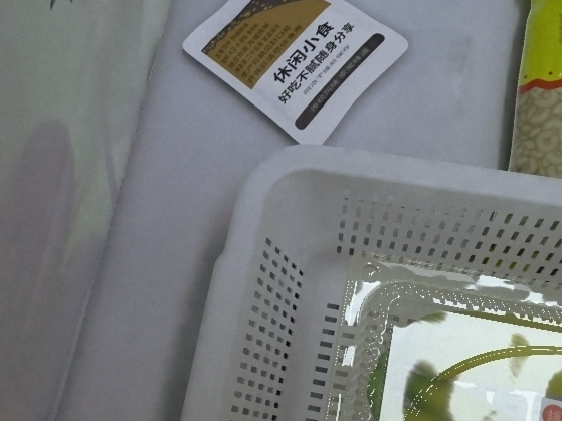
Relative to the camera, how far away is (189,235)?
484 millimetres

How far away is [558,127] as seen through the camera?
0.451 m

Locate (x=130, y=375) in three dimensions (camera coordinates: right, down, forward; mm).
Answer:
(-94, 103, 461)

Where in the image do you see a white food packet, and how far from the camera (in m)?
(257,53), 0.503 m

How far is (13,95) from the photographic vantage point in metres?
0.284

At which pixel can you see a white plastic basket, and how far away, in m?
(277, 198), 0.390 m

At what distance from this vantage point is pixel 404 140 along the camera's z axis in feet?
1.625

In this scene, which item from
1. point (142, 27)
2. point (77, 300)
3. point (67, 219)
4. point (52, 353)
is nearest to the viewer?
point (67, 219)

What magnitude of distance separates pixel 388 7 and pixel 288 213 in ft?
0.645

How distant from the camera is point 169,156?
1.641 feet

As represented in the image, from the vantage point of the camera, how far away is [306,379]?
0.449 m

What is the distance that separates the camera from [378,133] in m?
0.497

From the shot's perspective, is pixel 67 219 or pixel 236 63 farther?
pixel 236 63

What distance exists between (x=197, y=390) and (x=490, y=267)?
0.616 ft

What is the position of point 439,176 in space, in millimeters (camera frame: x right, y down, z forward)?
(78, -17, 376)

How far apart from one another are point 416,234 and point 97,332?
20.8 cm

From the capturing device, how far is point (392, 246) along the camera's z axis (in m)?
0.476

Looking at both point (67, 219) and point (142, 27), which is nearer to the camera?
point (67, 219)

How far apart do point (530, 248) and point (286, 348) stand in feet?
0.476
